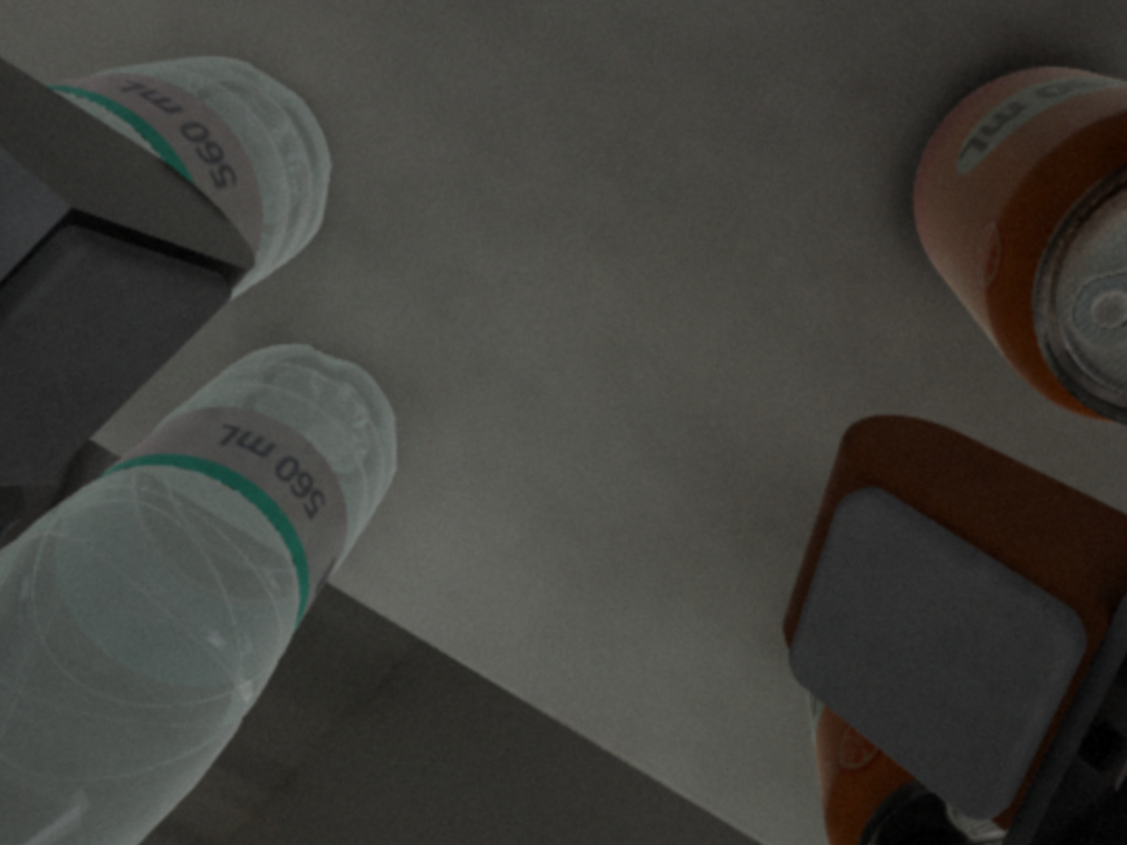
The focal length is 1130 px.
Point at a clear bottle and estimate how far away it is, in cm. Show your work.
Location: (84, 620)
Edges: (20, 536), (244, 715)
Apparent size = sqrt((244 - 20)^2 + (715 - 536)^2) = 287 px
Real size: about 5.7 cm
Depth = focal length * real size / apparent size = 1130 * 5.7 / 287 = 22.4 cm
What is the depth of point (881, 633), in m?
0.10
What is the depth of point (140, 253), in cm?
8.7
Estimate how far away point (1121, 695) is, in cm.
9.4
